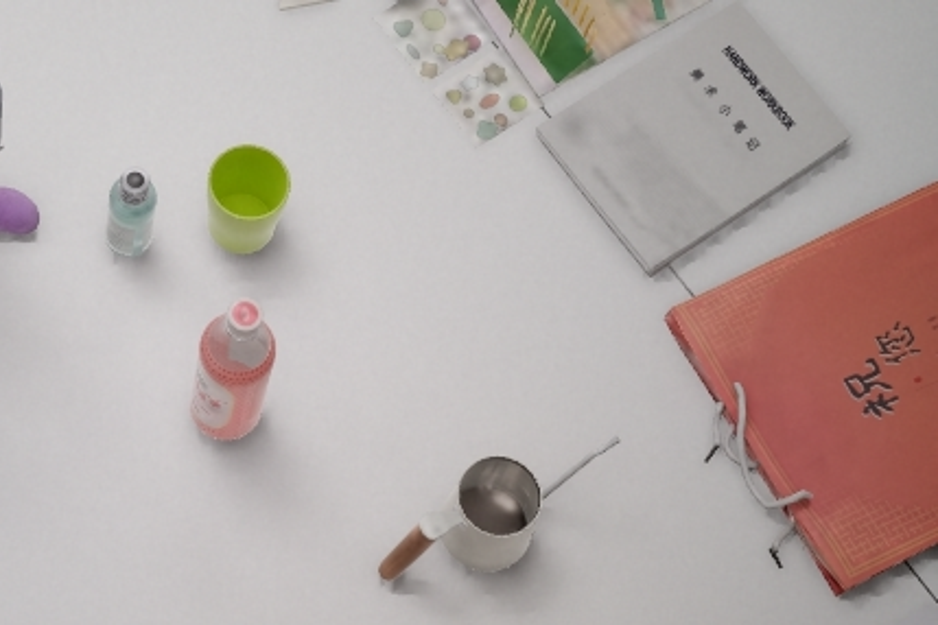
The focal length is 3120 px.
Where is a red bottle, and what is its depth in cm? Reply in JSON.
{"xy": [221, 357], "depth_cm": 254.7}
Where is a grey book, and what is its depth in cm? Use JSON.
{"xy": [702, 103], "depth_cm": 283.3}
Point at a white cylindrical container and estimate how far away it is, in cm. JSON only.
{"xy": [499, 486], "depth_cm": 269.6}
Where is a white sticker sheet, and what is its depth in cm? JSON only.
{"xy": [451, 33], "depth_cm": 285.1}
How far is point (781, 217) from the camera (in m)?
2.816
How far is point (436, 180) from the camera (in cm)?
280.0
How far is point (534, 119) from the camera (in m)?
2.830
